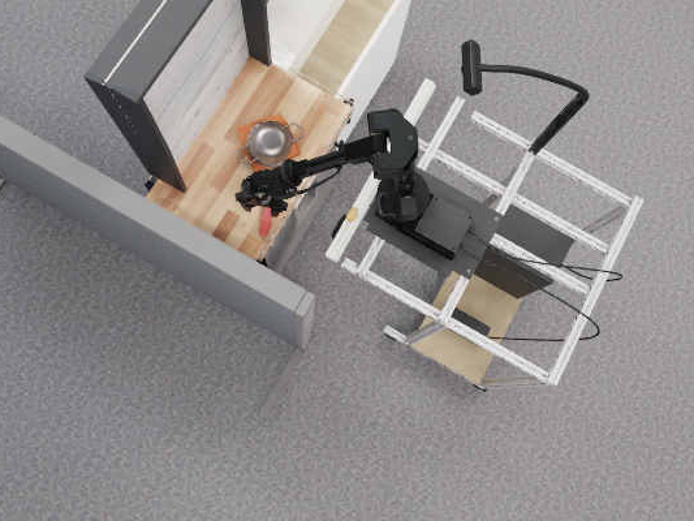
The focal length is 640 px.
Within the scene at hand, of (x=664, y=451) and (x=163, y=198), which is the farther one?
(x=664, y=451)

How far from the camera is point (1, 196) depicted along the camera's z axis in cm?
190.9

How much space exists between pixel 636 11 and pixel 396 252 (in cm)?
121.6

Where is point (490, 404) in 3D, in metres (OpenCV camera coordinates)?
(0.423, 0.425, 1.879)

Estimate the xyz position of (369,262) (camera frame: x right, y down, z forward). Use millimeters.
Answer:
(46, 4, 1321)

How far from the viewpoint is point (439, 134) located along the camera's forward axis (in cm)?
139.7

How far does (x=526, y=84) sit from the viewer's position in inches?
82.90

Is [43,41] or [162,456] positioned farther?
[43,41]

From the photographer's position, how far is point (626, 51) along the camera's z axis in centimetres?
215.8

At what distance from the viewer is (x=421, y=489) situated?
1816 millimetres

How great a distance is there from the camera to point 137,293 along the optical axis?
6.157ft

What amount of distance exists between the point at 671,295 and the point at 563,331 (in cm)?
37.7

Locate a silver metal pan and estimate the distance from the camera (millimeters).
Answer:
[272, 143], 1322 millimeters

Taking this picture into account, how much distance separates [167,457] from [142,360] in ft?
0.924

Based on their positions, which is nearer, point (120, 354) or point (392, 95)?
point (120, 354)

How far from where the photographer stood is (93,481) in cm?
176.3

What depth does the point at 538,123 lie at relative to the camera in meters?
2.079

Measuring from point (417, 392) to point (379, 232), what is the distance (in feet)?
2.342

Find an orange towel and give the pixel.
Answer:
(242, 132)
